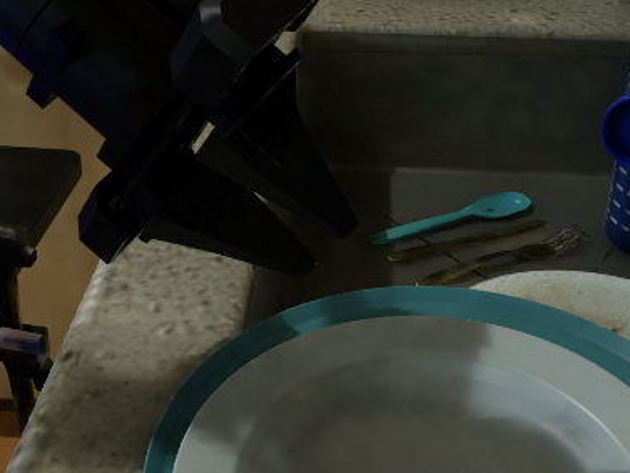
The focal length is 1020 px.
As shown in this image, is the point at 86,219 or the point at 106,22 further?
the point at 86,219

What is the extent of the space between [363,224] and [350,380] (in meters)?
0.480

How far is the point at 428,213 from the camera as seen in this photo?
99.2cm

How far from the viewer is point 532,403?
1.605ft

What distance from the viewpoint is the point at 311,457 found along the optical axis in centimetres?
46.8

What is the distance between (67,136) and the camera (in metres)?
1.457

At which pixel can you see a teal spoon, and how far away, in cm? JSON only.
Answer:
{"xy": [482, 208], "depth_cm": 98.9}

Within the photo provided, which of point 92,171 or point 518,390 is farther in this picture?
point 92,171

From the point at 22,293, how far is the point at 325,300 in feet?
3.773

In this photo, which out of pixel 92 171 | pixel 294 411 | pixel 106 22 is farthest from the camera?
pixel 92 171

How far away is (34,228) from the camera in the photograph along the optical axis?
780mm

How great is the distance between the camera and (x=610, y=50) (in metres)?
0.974

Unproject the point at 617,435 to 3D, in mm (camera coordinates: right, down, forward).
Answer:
(136, 89, 458)

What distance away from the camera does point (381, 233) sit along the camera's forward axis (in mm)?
947

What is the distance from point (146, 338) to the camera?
554mm

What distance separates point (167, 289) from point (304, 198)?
0.198 meters

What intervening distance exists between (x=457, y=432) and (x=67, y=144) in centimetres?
109.2

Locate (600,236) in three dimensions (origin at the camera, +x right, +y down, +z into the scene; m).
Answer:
(0.271, 0.000, 0.959)
